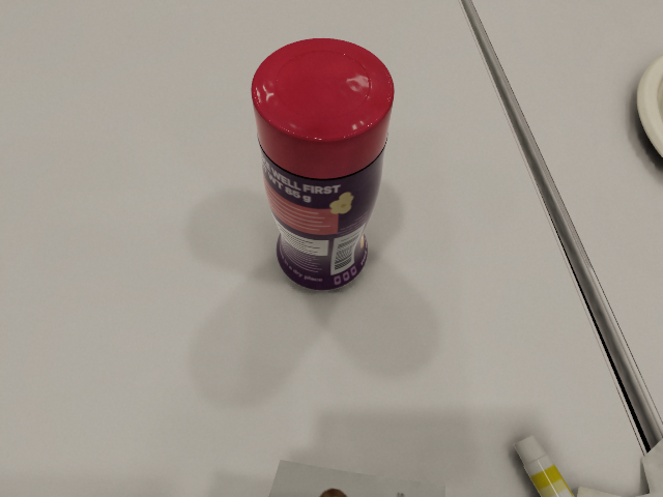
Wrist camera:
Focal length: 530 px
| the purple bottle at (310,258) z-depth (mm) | 246 |
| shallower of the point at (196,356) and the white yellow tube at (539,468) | white yellow tube at (539,468) |
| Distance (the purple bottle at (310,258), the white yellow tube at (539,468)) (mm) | 134 |
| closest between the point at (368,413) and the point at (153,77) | point at (368,413) |
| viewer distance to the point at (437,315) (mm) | 268 |
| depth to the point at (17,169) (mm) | 309 |
